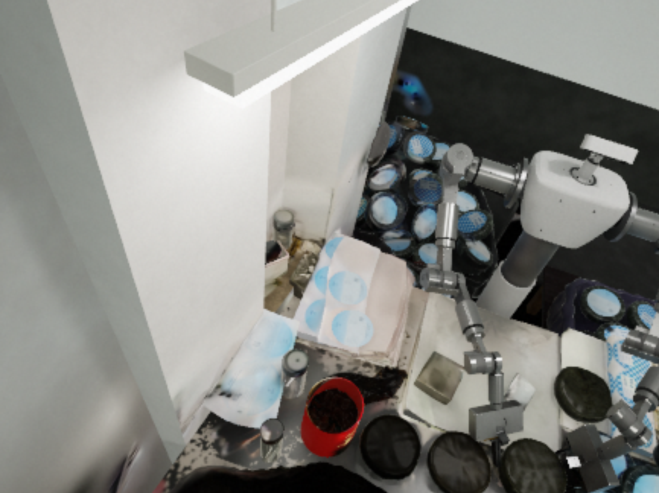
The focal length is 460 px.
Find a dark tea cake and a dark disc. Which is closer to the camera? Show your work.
Dark tea cake: pixel (467, 460), depth ≈ 138.2 cm
Dark disc: pixel (574, 399), depth ≈ 158.3 cm
Compare the depths: 138.2 < 158.3
Closer: dark tea cake
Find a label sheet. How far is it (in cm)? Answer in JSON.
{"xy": [311, 329], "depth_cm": 157.6}
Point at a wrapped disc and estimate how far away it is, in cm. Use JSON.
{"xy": [407, 244], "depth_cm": 231.3}
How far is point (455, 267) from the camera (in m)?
2.392
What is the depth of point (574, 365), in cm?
174.8
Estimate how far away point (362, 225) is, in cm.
244.9
